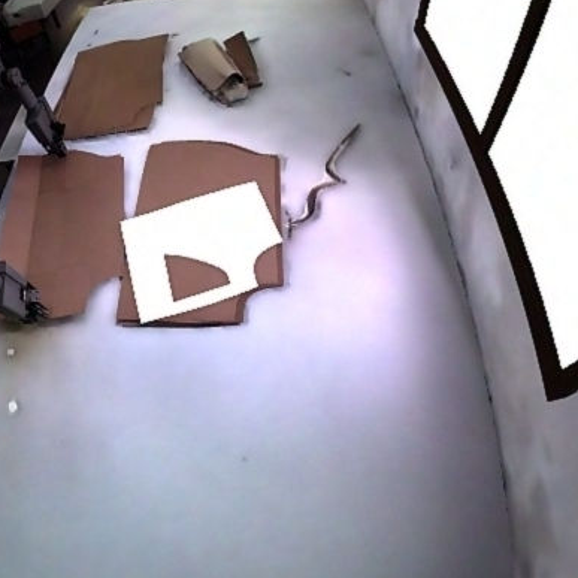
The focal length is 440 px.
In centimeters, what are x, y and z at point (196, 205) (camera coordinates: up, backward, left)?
(21.2, -109.9, 23.7)

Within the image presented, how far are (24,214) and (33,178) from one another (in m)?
0.132

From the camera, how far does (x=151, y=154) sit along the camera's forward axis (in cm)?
118.6

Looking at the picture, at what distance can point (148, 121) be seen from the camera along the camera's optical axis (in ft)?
4.033

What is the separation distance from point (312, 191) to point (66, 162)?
0.734 m

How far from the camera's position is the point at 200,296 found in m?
0.988

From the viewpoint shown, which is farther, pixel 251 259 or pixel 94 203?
pixel 94 203

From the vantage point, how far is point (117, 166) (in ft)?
3.770

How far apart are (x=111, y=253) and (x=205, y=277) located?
26.1cm

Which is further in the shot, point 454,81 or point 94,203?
point 94,203

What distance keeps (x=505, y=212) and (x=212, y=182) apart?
0.739 metres

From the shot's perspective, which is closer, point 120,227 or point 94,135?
point 120,227

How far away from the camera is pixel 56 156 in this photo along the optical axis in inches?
45.89

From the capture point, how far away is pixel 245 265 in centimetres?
102.2

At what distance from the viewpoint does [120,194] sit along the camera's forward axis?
1.119 meters

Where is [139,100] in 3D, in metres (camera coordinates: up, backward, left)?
(0.606, -1.289, 0.489)

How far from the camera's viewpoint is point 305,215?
108.1cm
